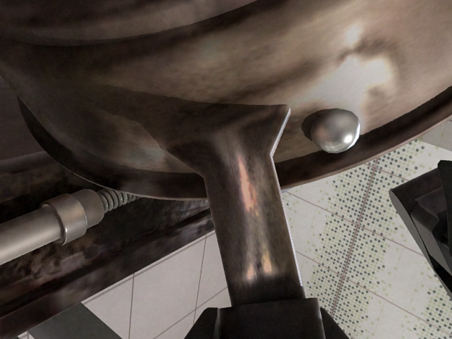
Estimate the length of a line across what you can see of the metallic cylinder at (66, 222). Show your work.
Actual size ≈ 2.7 cm
Edge pixels: (56, 197), (73, 239)
Size in the image = √((73 − 56)² + (239 − 197)²) = 45 px
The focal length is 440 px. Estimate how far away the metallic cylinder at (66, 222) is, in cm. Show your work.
Depth = focal length × actual size ÷ size in the image = 440 × 2.7 ÷ 45 = 26.4 cm
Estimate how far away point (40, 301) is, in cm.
27.9
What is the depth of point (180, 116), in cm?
9.9
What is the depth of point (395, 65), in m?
0.093
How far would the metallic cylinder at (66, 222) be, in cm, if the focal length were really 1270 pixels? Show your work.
Depth = focal length × actual size ÷ size in the image = 1270 × 2.7 ÷ 45 = 76.2 cm
